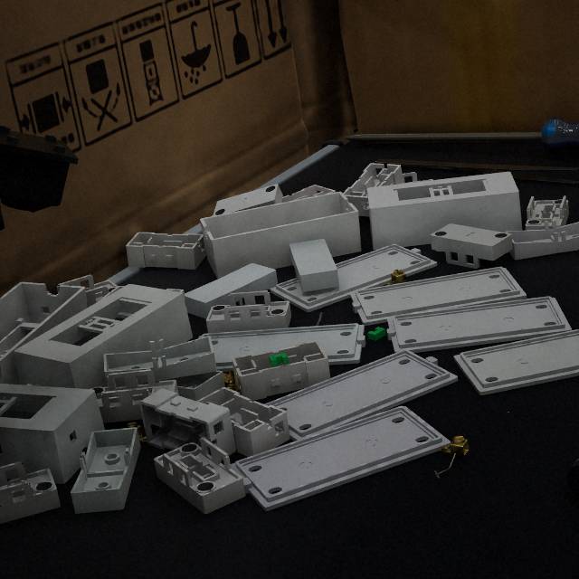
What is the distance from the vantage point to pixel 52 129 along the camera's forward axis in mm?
668

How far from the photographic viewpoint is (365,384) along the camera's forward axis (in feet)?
1.821

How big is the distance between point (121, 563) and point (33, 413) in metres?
0.111

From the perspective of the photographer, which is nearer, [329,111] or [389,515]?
[389,515]

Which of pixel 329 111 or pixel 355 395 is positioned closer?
pixel 355 395

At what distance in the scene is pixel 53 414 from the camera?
1.700 feet

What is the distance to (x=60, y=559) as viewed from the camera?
18.36 inches

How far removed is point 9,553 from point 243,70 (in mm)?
403

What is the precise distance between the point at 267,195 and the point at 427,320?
0.167 metres

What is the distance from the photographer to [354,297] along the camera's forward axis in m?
0.640

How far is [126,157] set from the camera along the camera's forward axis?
71.9 centimetres

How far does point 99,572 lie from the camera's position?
456 mm

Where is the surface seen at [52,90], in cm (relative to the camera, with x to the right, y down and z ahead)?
(-11.8, -9.9, 66.7)

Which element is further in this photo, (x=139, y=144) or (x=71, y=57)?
(x=139, y=144)

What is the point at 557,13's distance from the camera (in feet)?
2.562

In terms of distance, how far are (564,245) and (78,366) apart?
250 mm

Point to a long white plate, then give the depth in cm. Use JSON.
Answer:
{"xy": [349, 462], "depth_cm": 49.8}

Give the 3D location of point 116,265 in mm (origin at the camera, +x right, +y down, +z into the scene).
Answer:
(-93, -13, 718)

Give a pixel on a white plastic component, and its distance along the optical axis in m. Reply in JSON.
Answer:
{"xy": [15, 494], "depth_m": 0.496}
